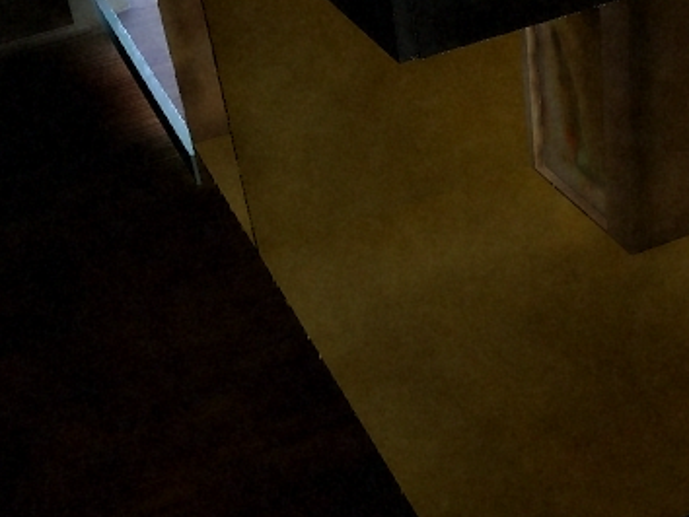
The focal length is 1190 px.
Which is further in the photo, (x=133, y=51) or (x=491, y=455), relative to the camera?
(x=133, y=51)

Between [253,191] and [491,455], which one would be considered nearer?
[491,455]

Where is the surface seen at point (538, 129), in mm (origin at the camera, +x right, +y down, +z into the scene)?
(394, -264, 2430)

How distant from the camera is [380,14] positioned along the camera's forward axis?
45.66 inches

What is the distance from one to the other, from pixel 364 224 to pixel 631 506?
2.950ft

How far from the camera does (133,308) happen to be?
2.486m

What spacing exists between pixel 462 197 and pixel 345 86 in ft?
1.189

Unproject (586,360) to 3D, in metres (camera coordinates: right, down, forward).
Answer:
(0.397, 0.167, 1.966)

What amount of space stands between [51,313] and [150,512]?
67.5cm

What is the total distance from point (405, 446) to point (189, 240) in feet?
3.231

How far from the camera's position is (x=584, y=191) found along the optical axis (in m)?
2.344

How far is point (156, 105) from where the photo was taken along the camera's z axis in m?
3.145

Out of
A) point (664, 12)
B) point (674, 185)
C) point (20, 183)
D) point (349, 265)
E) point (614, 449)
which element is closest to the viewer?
point (614, 449)

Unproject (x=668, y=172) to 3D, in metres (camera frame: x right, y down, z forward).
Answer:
(0.574, -0.154, 2.120)

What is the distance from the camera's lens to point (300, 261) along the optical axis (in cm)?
232.8

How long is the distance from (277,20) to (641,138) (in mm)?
675

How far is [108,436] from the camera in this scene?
2.161 metres

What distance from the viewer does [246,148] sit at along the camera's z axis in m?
2.243

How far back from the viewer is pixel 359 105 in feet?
7.492

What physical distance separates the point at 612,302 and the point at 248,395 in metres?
0.676

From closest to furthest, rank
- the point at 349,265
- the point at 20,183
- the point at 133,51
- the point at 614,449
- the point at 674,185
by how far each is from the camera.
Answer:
the point at 614,449 → the point at 674,185 → the point at 349,265 → the point at 20,183 → the point at 133,51

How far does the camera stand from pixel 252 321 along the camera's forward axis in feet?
7.829
